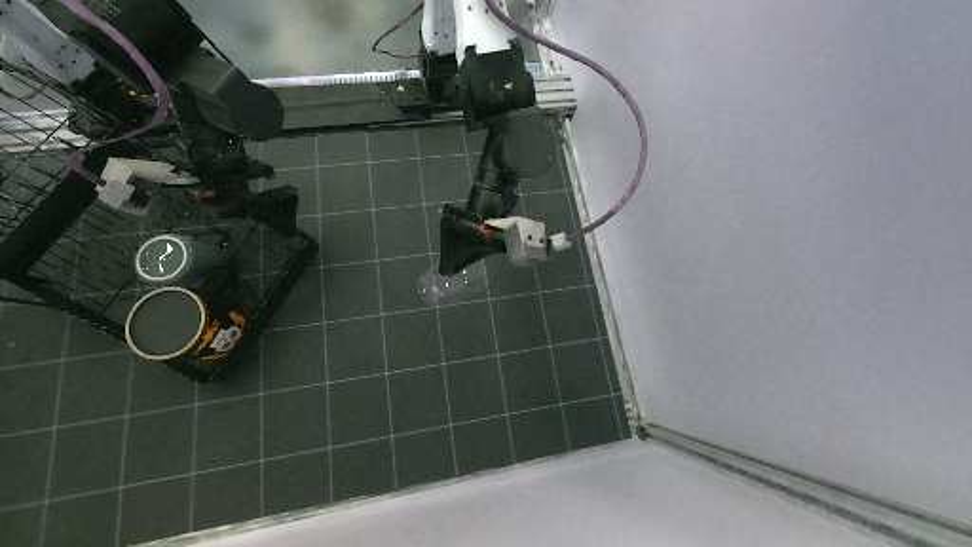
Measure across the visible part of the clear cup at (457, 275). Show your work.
Physical size ≈ 11.5 cm
Opposite edges: (417, 292), (484, 264)
Size in the image = √((484 − 417)² + (292 − 264)²) = 73 px
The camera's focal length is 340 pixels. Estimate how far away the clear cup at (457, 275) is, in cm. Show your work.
Distance = focal length × physical size ÷ size in the image = 340 × 11.5 ÷ 73 = 53.6 cm
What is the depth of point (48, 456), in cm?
54.4
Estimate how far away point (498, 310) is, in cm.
67.3
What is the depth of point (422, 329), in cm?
64.9
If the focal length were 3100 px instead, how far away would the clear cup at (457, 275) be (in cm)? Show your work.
Distance = focal length × physical size ÷ size in the image = 3100 × 11.5 ÷ 73 = 488.4 cm
